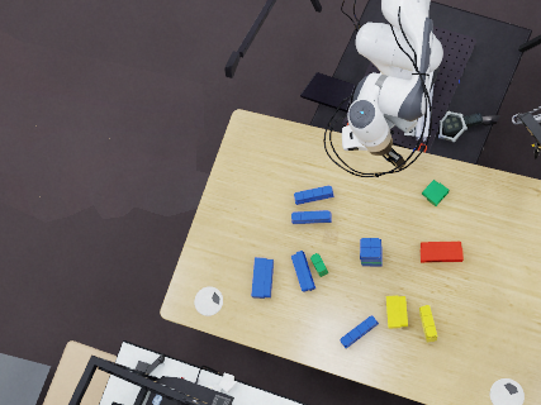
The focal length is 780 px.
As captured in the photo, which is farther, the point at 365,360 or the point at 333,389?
the point at 333,389

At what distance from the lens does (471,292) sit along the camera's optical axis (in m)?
2.345

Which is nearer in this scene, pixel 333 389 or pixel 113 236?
pixel 333 389

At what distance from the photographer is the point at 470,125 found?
2.588m

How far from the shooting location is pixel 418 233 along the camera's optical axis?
242.9cm

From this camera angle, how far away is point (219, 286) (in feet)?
8.154

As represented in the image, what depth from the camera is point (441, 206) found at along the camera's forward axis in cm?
244.3

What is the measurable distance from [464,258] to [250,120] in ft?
2.770

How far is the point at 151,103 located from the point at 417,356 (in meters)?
1.897

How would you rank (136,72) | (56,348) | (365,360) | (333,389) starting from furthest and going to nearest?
(136,72)
(56,348)
(333,389)
(365,360)

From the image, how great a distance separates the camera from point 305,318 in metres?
2.406

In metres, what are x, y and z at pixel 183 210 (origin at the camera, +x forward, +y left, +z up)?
(3.438, 0.389, -0.037)

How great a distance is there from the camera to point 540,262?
7.674 feet

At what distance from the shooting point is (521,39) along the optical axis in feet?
8.737

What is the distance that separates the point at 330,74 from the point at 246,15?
1.713 feet

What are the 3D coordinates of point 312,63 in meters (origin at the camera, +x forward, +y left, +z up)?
(3.555, -0.191, 0.635)

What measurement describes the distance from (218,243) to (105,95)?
1.466 metres
